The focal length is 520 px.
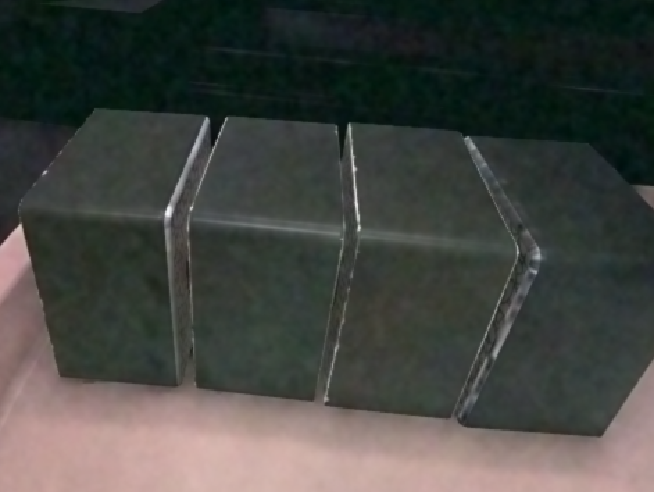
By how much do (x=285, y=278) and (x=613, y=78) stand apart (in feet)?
0.585

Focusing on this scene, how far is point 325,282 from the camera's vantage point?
73mm

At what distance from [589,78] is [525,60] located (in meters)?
0.090

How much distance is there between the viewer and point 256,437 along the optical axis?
8.2 centimetres

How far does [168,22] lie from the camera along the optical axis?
0.164 m

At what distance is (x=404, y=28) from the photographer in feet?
1.046

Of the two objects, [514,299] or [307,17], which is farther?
[307,17]

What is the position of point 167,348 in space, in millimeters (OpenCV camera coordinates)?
(-27, 17, 81)

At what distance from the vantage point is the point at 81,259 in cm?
6.9

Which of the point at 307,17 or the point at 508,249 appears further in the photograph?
the point at 307,17

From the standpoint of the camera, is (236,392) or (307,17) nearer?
(236,392)

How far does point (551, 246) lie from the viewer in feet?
0.233

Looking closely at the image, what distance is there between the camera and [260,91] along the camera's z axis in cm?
19.7

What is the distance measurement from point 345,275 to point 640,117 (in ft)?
0.559

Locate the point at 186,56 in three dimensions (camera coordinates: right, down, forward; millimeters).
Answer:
(-55, -72, 187)

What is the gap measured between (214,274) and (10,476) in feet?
0.142

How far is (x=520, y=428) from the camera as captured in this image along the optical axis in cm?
8.9
